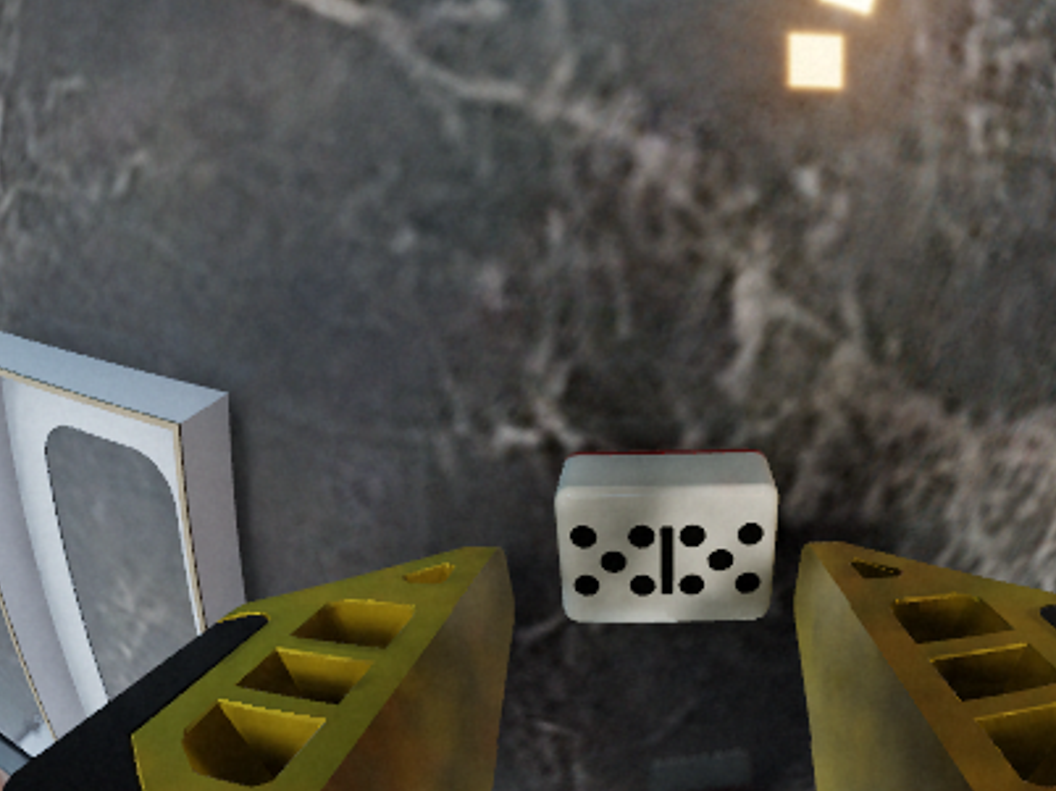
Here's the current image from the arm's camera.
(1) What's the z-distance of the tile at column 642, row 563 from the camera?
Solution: ~3.5 in.
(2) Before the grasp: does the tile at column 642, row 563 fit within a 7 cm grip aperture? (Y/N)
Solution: Y.
